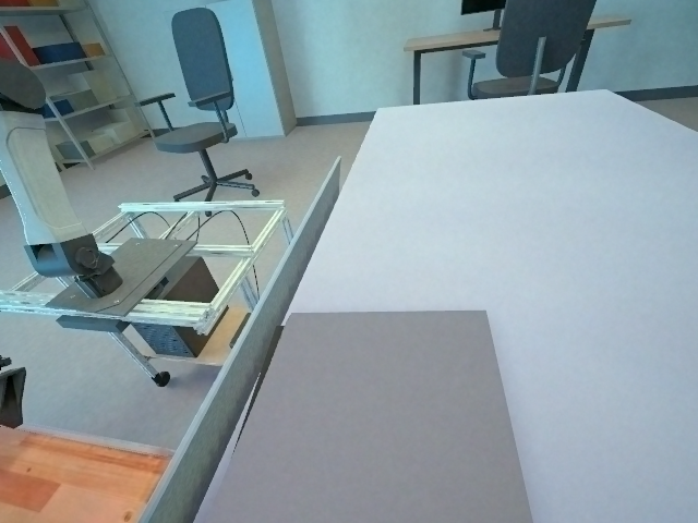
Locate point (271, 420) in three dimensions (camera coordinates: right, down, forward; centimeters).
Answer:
(-6.5, 13.2, 25.7)

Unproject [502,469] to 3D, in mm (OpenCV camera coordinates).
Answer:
(105, 143, 212)

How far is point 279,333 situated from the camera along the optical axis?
0.339 meters

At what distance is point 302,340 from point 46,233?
0.488 m

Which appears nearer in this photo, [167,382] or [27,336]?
[167,382]

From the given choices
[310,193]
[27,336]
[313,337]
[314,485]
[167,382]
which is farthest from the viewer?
[310,193]

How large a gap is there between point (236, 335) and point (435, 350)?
0.855m

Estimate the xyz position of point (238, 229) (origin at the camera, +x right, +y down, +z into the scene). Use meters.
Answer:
(-0.702, -0.204, 1.958)

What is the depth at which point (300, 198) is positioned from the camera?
2192 mm

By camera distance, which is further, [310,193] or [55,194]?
[310,193]

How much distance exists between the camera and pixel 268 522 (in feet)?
0.669

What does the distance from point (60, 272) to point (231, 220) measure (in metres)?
1.596

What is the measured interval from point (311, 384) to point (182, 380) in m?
1.084

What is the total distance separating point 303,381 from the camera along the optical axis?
0.281 meters

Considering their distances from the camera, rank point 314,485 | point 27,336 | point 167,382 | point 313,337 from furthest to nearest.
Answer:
point 27,336 → point 167,382 → point 313,337 → point 314,485

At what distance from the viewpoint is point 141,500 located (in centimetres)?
37.9

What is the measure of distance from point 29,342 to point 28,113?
4.746 feet

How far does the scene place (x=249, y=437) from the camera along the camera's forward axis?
0.248m

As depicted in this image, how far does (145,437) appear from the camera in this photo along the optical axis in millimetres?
986

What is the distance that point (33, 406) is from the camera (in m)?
1.123

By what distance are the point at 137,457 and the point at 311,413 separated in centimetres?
33.3

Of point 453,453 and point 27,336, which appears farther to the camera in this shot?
point 27,336

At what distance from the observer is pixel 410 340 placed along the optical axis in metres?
0.302
